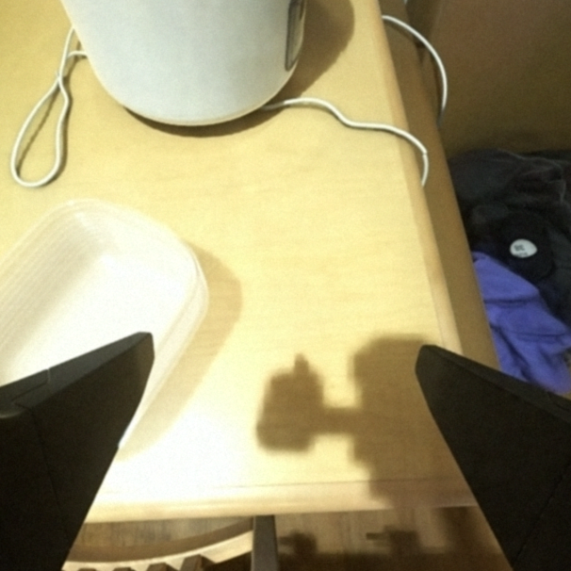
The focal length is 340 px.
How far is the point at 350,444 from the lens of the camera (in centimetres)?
29.9

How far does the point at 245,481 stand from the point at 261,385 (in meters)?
0.084

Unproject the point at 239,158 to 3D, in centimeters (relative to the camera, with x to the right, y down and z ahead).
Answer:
(-5.8, -15.2, 42.4)

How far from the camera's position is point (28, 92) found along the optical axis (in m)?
0.449

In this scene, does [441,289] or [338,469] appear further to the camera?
[441,289]

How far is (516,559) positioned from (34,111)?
0.569m

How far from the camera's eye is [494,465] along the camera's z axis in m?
0.078

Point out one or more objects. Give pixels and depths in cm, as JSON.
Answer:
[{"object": "rice cooker power cord", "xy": [52, 174], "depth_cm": 39.0}, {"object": "wooden chair", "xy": [263, 547], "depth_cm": 37.1}]

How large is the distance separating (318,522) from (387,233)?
35.60 inches

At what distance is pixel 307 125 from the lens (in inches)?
17.76

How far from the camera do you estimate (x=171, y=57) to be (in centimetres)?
33.4

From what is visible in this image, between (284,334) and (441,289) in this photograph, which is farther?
(441,289)

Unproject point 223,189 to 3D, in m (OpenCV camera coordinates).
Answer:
(-0.075, -0.110, 0.404)

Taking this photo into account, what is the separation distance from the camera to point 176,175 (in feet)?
1.339

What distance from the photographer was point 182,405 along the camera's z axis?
30.1 centimetres

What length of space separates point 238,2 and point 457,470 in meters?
0.452

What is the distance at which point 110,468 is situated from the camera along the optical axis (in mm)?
274

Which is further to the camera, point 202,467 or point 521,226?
point 521,226
